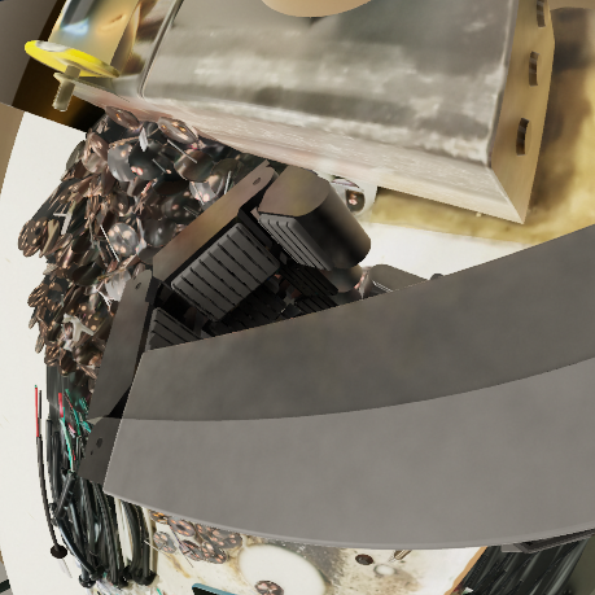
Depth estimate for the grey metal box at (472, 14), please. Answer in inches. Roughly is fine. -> 4 inches
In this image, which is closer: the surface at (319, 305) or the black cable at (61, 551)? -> the surface at (319, 305)
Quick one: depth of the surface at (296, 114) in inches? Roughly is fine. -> 5 inches
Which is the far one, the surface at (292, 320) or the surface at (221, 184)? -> the surface at (221, 184)
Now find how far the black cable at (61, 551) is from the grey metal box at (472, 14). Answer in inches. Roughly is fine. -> 25 inches
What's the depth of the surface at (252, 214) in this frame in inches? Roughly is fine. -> 5 inches
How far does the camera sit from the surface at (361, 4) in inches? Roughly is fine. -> 4 inches
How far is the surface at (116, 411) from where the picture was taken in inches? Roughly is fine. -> 4 inches
